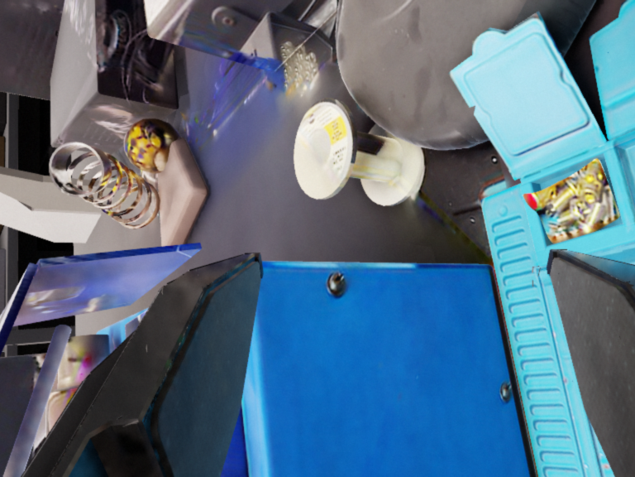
* **pixel x=597, y=175 horizontal offset from tool tip:** right by 3.3 inches
* **pixel x=632, y=107 left-right relation to gripper:** right
* **the soldering iron holder at x=186, y=180 lateral side vs the fingertips:** left
* **the soldering iron holder at x=186, y=180 approach depth from the jaw tips:** 14.3 inches
* **left or right from the gripper to the cream spool at x=327, y=139:** left
